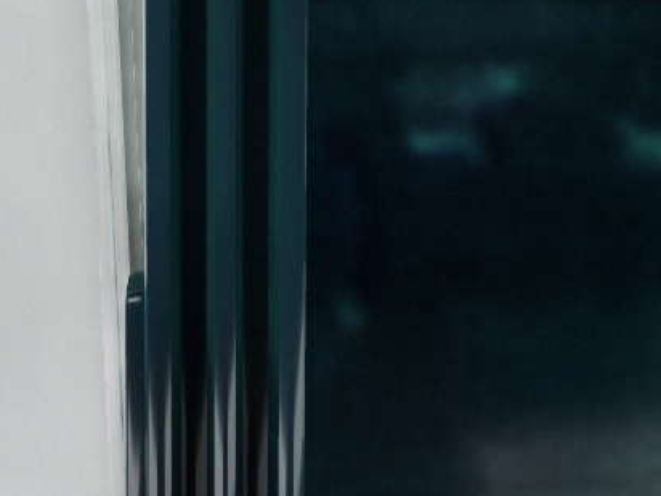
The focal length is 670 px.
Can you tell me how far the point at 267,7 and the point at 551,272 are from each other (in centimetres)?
18.8

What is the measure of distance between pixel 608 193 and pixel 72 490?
284 millimetres

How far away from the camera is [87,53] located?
315 millimetres

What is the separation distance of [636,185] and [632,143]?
1.3 cm

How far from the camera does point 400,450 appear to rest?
216mm

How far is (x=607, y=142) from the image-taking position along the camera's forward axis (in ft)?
0.71

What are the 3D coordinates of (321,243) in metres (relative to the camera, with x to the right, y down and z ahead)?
(-0.003, -0.002, 0.206)

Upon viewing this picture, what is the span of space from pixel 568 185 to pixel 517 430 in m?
0.08

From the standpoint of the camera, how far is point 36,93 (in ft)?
1.02

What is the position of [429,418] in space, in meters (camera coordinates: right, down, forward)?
(0.029, 0.052, 0.217)

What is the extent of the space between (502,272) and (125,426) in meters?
0.18

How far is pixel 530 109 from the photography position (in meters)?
0.21

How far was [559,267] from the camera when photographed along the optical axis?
8.62 inches

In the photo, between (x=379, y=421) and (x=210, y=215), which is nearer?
(x=210, y=215)

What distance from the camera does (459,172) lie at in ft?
0.69

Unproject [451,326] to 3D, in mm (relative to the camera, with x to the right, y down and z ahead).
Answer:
(36, 24, 215)

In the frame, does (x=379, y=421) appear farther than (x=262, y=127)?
Yes

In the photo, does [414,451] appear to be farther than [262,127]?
Yes

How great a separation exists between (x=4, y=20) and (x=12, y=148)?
6.5 cm

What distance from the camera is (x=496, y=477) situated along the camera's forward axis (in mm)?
222

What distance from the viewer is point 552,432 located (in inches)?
8.81
